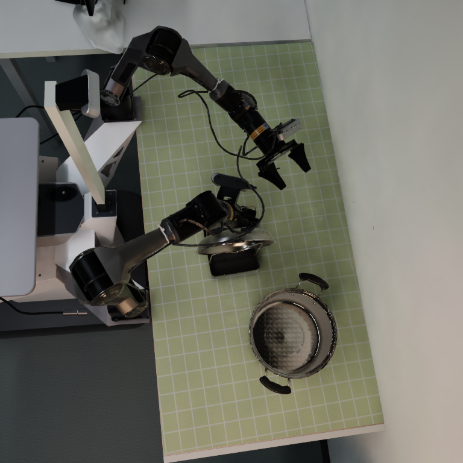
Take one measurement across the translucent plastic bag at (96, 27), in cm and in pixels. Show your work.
Actual size ≈ 14.8 cm
Opposite edges: (79, 27), (125, 27)
Size in the image = 125 - 79 = 46 px
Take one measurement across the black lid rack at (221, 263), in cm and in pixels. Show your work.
Actual size ≈ 13.9 cm
Opposite edges: (209, 269), (257, 257)
Size in the image = √((257 - 209)² + (269 - 257)²) = 49 px
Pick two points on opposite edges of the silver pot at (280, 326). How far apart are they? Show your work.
Actual size ≈ 22.9 cm
Opposite edges: (248, 342), (336, 325)
Size in the image = √((336 - 248)² + (342 - 325)²) = 90 px
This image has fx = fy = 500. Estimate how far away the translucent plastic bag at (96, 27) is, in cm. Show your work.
Depth = focal length × actual size / size in the image = 500 × 14.8 / 46 = 160.9 cm
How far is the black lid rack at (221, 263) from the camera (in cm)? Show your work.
Depth = focal length × actual size / size in the image = 500 × 13.9 / 49 = 141.8 cm
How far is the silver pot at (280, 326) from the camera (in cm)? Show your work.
Depth = focal length × actual size / size in the image = 500 × 22.9 / 90 = 127.2 cm
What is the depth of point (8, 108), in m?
2.351
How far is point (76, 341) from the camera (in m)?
2.071
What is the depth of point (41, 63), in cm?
243.0
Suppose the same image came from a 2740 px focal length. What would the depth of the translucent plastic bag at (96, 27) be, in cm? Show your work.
Depth = focal length × actual size / size in the image = 2740 × 14.8 / 46 = 881.6 cm
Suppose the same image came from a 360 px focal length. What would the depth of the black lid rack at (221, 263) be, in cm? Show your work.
Depth = focal length × actual size / size in the image = 360 × 13.9 / 49 = 102.1 cm
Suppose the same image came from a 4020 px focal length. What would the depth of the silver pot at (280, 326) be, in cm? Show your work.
Depth = focal length × actual size / size in the image = 4020 × 22.9 / 90 = 1022.9 cm
